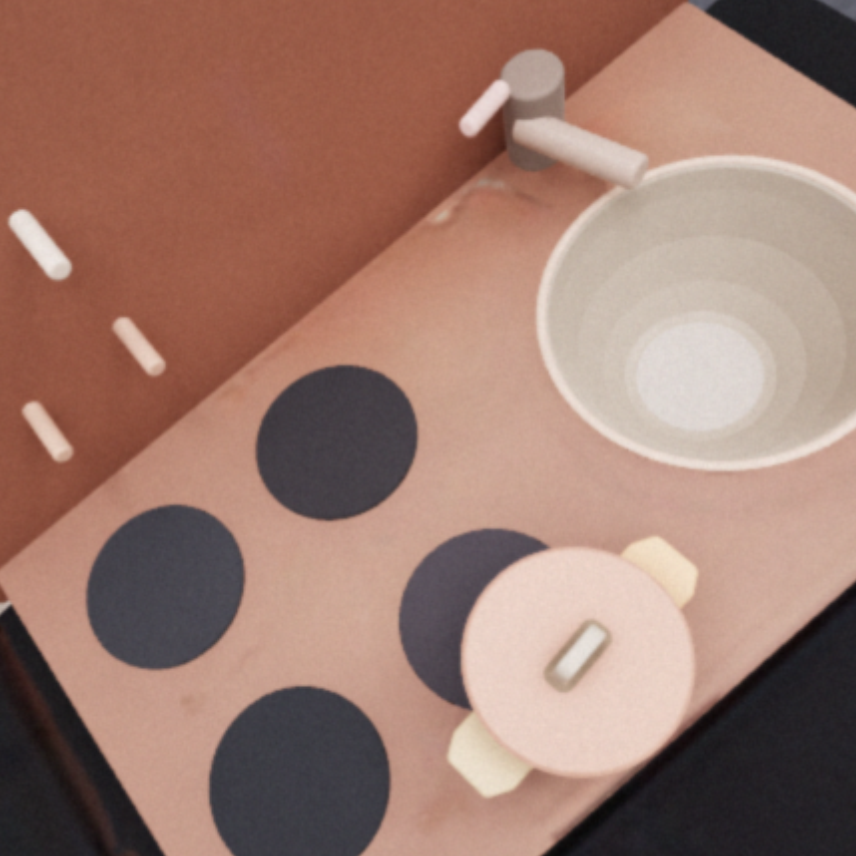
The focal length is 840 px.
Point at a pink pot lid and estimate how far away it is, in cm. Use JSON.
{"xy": [593, 703], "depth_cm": 35.5}
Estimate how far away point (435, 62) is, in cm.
45.6
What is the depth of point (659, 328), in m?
0.574
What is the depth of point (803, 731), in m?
0.440
